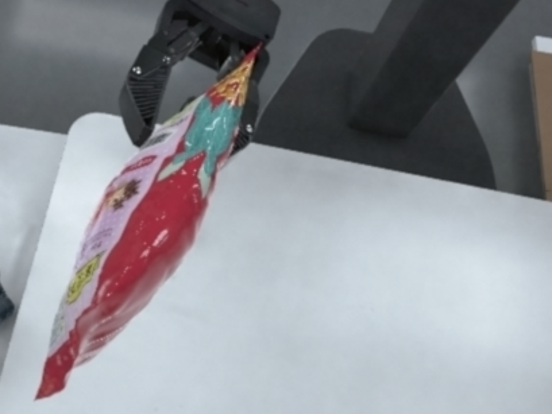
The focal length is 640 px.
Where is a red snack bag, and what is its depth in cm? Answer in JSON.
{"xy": [100, 285], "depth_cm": 33.4}
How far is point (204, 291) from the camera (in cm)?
79.8
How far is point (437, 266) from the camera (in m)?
0.84
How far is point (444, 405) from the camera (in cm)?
77.3
